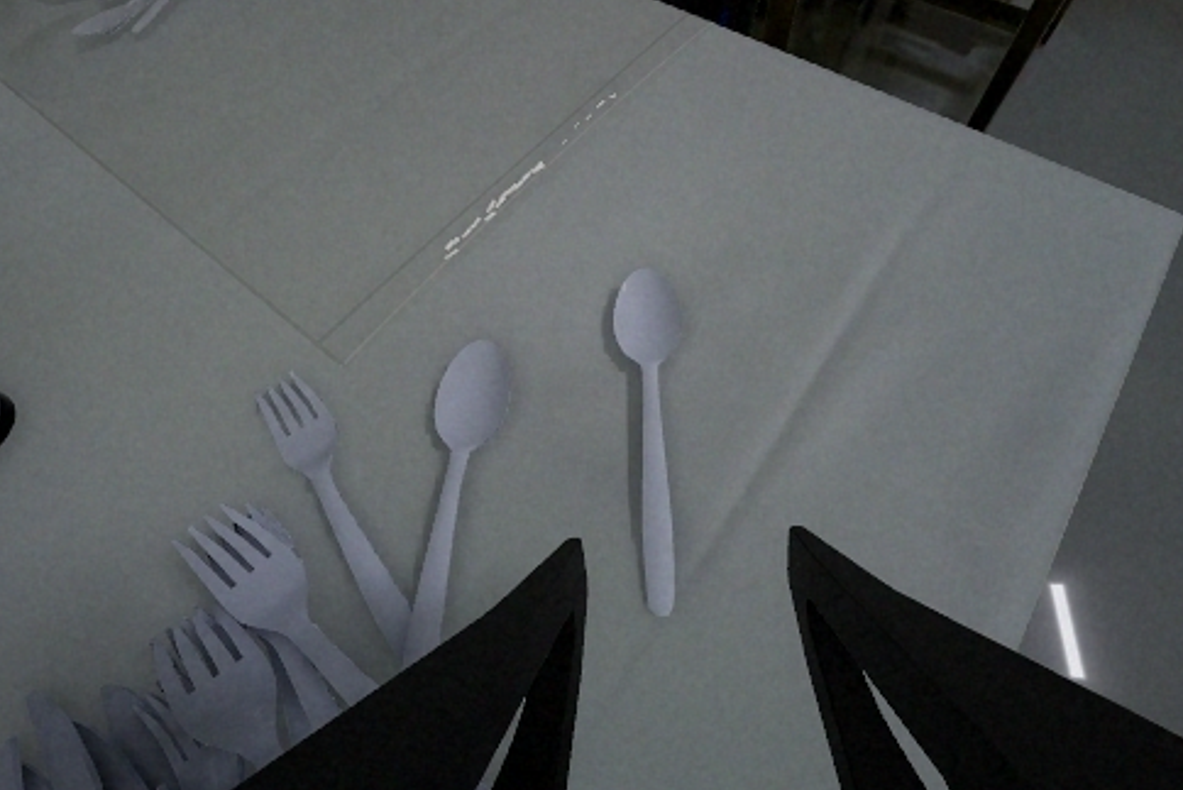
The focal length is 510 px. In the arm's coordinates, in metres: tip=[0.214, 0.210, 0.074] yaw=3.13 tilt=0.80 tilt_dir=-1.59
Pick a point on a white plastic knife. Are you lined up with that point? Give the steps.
White plastic knife: at (64, 759)
Going straight down, the gripper lands at: (683, 576)
Offset right in the image: about -0.210 m
Offset up in the image: about -0.046 m
Image right, in the arm's axes = (cos(yaw), sin(yaw)) = (cos(3.13), sin(3.13)) = (-1.000, 0.012)
Image up, in the arm's axes = (-sin(yaw), cos(yaw)) = (-0.012, -1.000)
Move = offset right * image right + offset up * image up = -0.210 * (-1.000, 0.012) + (-0.046) * (-0.012, -1.000) = (0.211, 0.043) m
Target = tip + move = (0.214, 0.210) + (0.211, 0.043) = (0.425, 0.253) m
Distance to move = sqrt(0.211^2 + 0.043^2) = 0.215 m
Lined up (within 0.02 m)? 0.215 >= 0.02, so no
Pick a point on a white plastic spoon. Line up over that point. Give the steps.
White plastic spoon: at (648, 324)
Going straight down, the gripper lands at: (683, 576)
Offset right in the image: about -0.009 m
Offset up in the image: about 0.110 m
Image right, in the arm's axes = (cos(yaw), sin(yaw)) = (cos(3.13), sin(3.13)) = (-1.000, 0.012)
Image up, in the arm's axes = (-sin(yaw), cos(yaw)) = (-0.012, -1.000)
Move = offset right * image right + offset up * image up = -0.009 * (-1.000, 0.012) + 0.110 * (-0.012, -1.000) = (0.008, -0.110) m
Target = tip + move = (0.214, 0.210) + (0.008, -0.110) = (0.222, 0.100) m
Distance to move = sqrt(0.008^2 + (-0.110)^2) = 0.110 m
Lined up before moving (within 0.02 m)? 0.110 >= 0.02, so no
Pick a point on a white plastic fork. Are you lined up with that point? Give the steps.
White plastic fork: at (213, 717)
Going straight down, the gripper lands at: (683, 576)
Offset right in the image: about -0.150 m
Offset up in the image: about -0.035 m
Image right, in the arm's axes = (cos(yaw), sin(yaw)) = (cos(3.13), sin(3.13)) = (-1.000, 0.012)
Image up, in the arm's axes = (-sin(yaw), cos(yaw)) = (-0.012, -1.000)
Move = offset right * image right + offset up * image up = -0.150 * (-1.000, 0.012) + (-0.035) * (-0.012, -1.000) = (0.150, 0.033) m
Target = tip + move = (0.214, 0.210) + (0.150, 0.033) = (0.364, 0.243) m
Distance to move = sqrt(0.150^2 + 0.033^2) = 0.154 m
Lined up (within 0.02 m)? 0.154 >= 0.02, so no
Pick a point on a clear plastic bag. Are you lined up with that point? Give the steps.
Clear plastic bag: at (380, 25)
Going straight down, the gripper lands at: (683, 576)
Offset right in the image: about -0.182 m
Offset up in the image: about 0.354 m
Image right, in the arm's axes = (cos(yaw), sin(yaw)) = (cos(3.13), sin(3.13)) = (-1.000, 0.012)
Image up, in the arm's axes = (-sin(yaw), cos(yaw)) = (-0.012, -1.000)
Move = offset right * image right + offset up * image up = -0.182 * (-1.000, 0.012) + 0.354 * (-0.012, -1.000) = (0.178, -0.356) m
Target = tip + move = (0.214, 0.210) + (0.178, -0.356) = (0.392, -0.146) m
Distance to move = sqrt(0.178^2 + (-0.356)^2) = 0.398 m
Lined up (within 0.02 m)? 0.398 >= 0.02, so no
